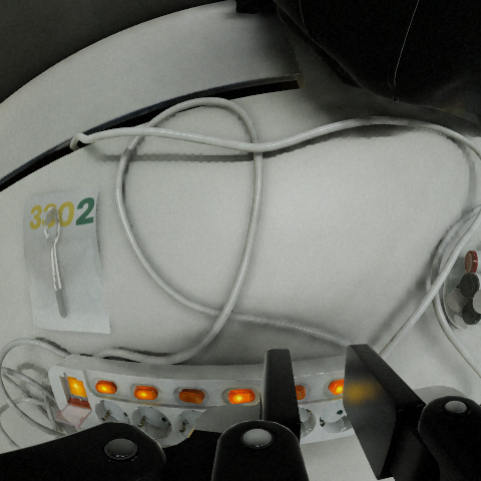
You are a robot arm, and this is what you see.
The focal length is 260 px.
Along where the gripper points, the separation between its tips and the printed rectangular sheet at [74, 225] is one hundred forty millimetres.
Looking through the camera, the spoon at [62, 310] is about two hundred seven millimetres away.
The side of the gripper that the surface at [114, 316] is on is the left.
